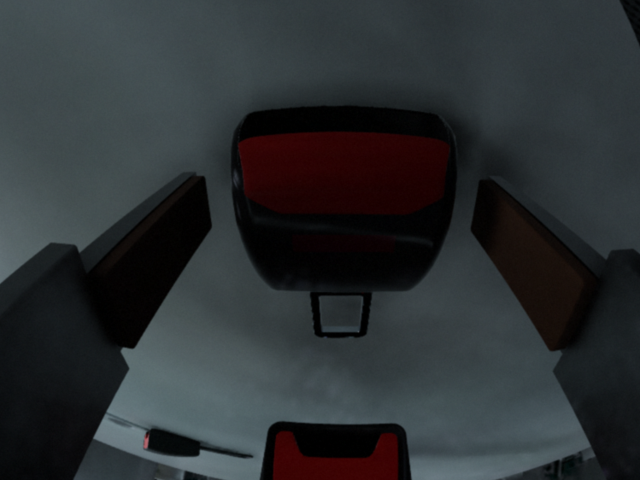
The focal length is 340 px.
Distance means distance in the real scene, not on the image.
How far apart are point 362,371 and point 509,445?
47.0 centimetres

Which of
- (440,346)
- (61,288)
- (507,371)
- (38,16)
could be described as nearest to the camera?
(61,288)

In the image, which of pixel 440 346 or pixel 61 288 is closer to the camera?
pixel 61 288

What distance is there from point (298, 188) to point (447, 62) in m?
0.048

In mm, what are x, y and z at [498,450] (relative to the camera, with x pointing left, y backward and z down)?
(-306, -464, 377)

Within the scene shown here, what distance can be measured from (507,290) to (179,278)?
13.9cm

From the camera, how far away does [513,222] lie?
0.205 feet

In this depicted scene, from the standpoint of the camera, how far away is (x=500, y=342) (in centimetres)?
16.4

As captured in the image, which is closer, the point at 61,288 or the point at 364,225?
the point at 61,288

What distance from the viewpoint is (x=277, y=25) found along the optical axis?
6.6 cm

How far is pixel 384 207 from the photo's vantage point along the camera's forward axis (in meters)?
0.065

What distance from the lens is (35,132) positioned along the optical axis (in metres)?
0.085

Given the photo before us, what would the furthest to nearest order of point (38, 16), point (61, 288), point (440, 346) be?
point (440, 346)
point (38, 16)
point (61, 288)

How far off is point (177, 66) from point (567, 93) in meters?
0.106

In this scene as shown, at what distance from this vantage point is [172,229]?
0.066 metres

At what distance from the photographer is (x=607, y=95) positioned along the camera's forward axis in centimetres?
6.8

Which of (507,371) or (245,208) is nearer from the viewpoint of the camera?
(245,208)

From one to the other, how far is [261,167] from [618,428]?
0.076 metres

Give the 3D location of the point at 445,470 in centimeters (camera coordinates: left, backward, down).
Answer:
(-26.7, -59.7, 51.0)

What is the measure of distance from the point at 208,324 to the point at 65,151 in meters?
0.102

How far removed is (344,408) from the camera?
237 millimetres

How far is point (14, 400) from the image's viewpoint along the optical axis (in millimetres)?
25

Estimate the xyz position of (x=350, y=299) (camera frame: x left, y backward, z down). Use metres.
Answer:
(-0.012, -0.136, 0.024)
